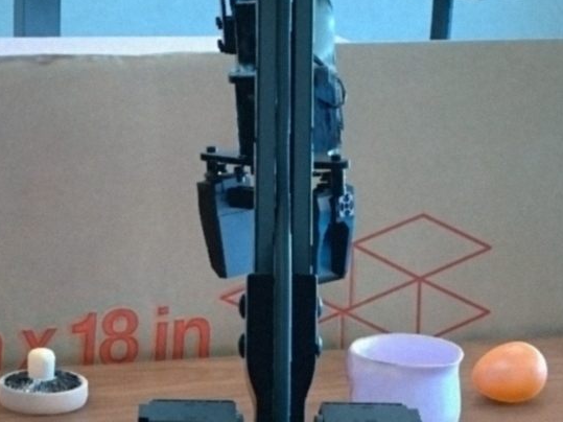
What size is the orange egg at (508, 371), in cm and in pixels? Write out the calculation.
True size ≈ 3.9 cm
Edge pixels: (472, 371), (547, 371)
Apparent size = 547 - 472 = 75 px
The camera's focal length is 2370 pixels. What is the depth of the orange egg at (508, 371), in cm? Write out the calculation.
Depth = focal length * true size / apparent size = 2370 * 3.9 / 75 = 123.2 cm
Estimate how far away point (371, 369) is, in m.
1.17
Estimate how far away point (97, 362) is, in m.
1.30
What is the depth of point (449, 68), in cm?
133.1
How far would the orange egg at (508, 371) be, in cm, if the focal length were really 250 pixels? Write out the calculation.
Depth = focal length * true size / apparent size = 250 * 3.9 / 75 = 13.0 cm
